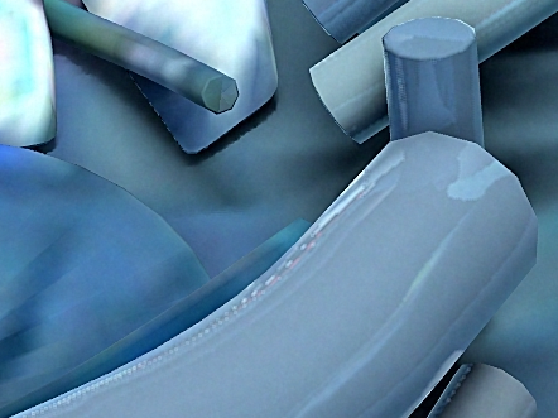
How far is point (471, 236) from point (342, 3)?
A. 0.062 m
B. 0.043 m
B.
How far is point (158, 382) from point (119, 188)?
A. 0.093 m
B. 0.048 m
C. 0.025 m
A.
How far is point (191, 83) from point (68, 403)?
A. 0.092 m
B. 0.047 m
A.
